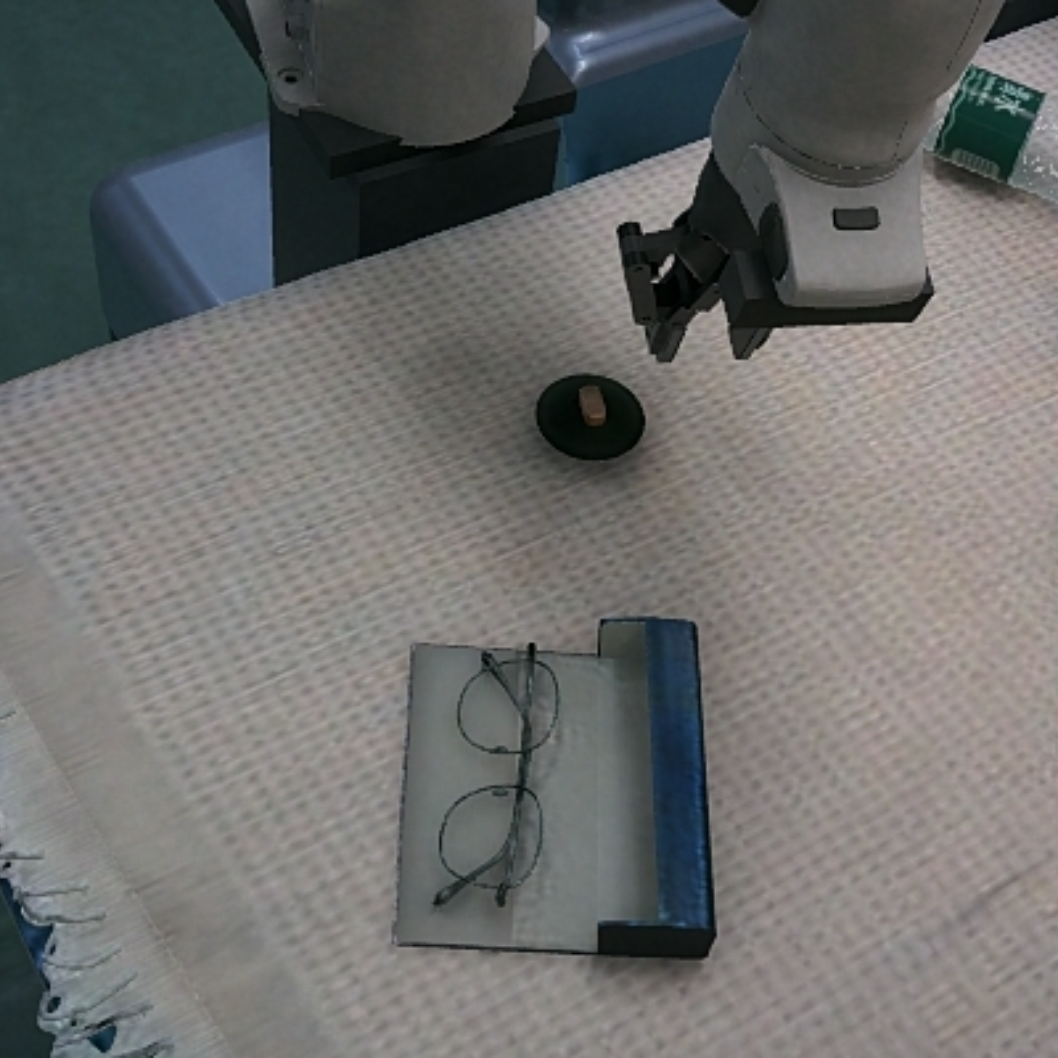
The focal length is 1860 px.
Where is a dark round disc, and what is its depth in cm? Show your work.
Location: (614, 427)
Endpoints: (534, 416), (644, 416)
Size in pixels = 644 - 534 = 110 px
True size ≈ 6.1 cm
Depth = focal length · true size / size in pixels = 1860 · 6.1 / 110 = 103.1 cm
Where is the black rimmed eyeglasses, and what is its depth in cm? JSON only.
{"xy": [490, 720], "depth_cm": 90.7}
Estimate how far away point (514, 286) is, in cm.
109.8
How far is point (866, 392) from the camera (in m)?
1.089
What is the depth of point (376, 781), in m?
0.893
